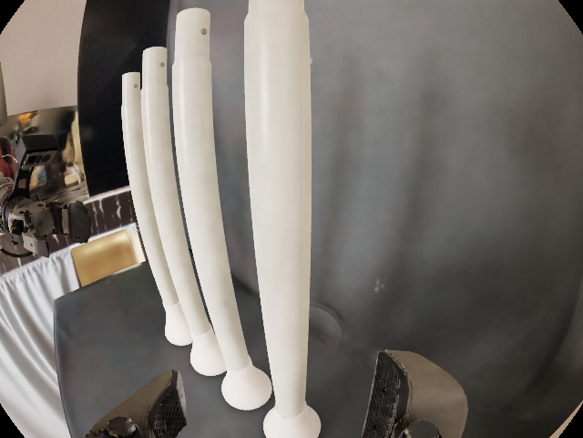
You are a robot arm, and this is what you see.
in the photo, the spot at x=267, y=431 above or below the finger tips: Below.
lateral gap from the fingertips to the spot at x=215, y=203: Left by 0.05 meters.
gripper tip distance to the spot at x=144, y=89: 0.23 meters.
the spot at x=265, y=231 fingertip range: 0.07 meters.
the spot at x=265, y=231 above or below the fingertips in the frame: Above.
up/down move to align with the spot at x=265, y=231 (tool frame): Up by 0.07 meters.
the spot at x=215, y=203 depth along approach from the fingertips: 0.07 meters.
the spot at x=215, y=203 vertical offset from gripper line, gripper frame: Up by 0.08 meters.
